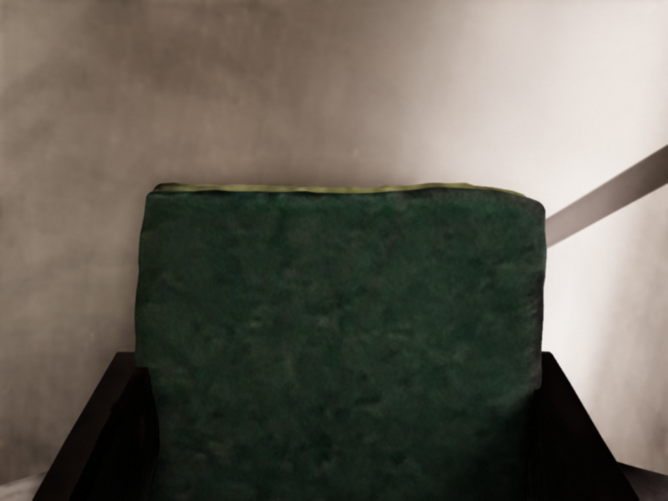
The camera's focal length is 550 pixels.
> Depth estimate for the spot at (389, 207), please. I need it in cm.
around 9 cm
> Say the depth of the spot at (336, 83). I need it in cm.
around 13 cm
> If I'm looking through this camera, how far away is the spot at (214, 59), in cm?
around 13 cm
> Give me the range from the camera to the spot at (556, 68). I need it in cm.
around 13 cm
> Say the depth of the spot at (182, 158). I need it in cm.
around 13 cm
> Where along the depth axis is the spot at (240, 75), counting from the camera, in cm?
around 13 cm
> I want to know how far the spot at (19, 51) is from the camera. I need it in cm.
around 13 cm
